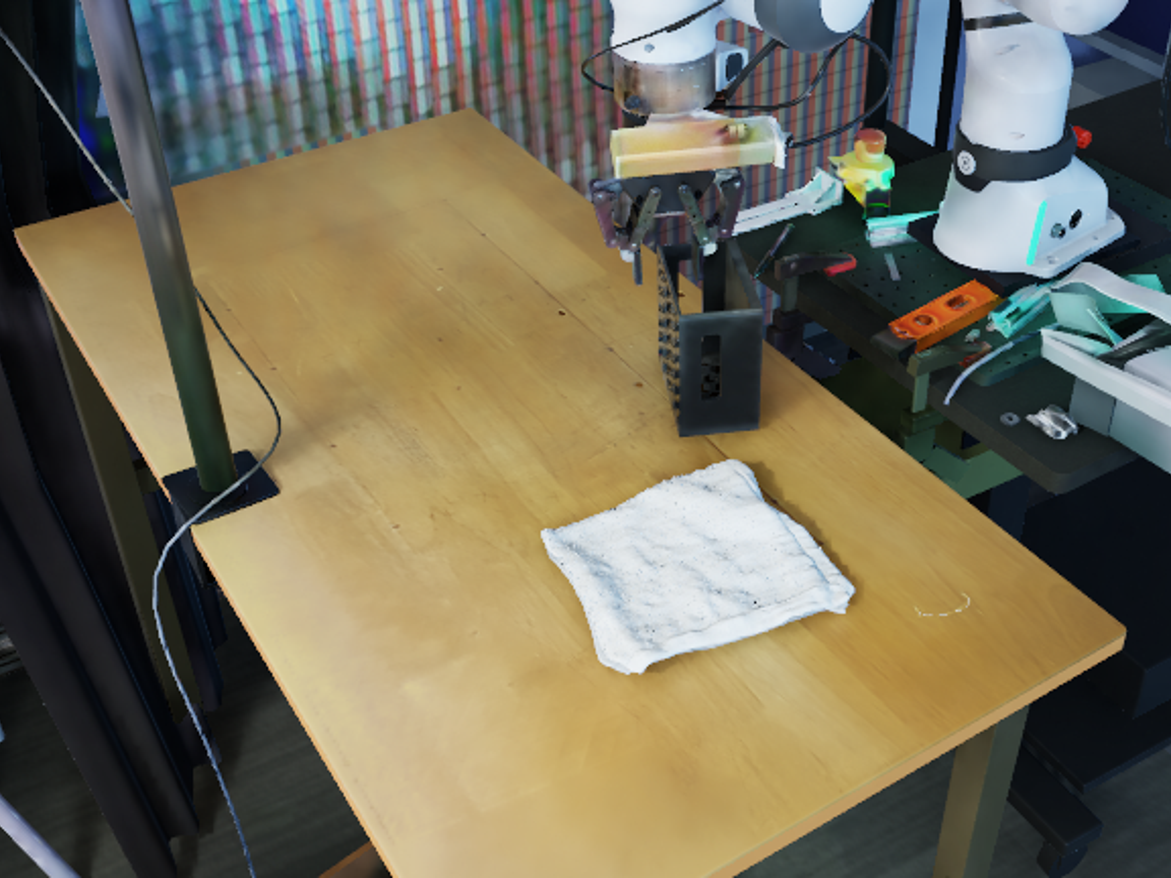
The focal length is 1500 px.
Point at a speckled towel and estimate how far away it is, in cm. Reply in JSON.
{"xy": [659, 598], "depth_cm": 122.8}
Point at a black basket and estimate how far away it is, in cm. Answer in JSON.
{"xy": [730, 322], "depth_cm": 135.2}
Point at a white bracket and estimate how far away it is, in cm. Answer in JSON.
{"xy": [810, 196], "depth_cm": 189.3}
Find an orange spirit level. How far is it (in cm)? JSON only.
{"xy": [895, 334], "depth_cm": 159.3}
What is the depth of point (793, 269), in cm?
169.9
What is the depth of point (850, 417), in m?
1.447
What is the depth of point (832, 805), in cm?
108.0
